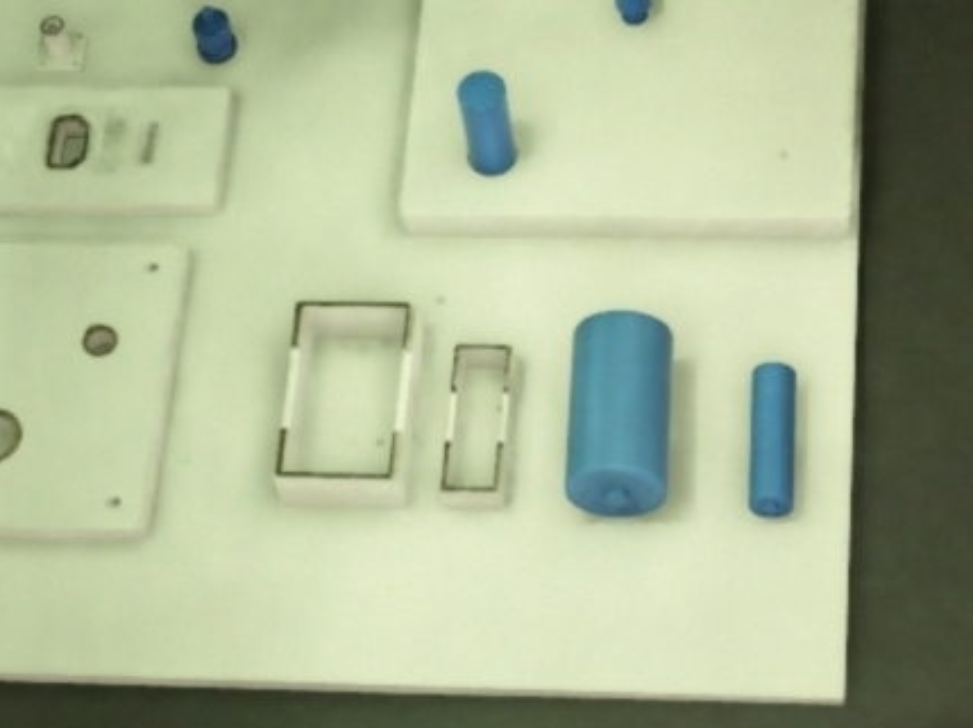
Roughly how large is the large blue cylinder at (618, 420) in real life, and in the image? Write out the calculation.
True size ≈ 6.5 cm
Edge pixels: (615, 517), (623, 310)
Size in pixels = √((623 - 615)² + (517 - 310)²) = 207 px
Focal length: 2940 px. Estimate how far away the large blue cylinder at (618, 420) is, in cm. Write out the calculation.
Distance from the camera = focal length · true size / size in pixels = 2940 · 6.5 / 207 = 92.3 cm
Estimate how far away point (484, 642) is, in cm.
91.9
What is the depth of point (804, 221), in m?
0.96
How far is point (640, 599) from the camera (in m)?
0.92
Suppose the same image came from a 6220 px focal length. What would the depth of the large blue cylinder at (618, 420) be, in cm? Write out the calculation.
Distance from the camera = focal length · true size / size in pixels = 6220 · 6.5 / 207 = 195.3 cm
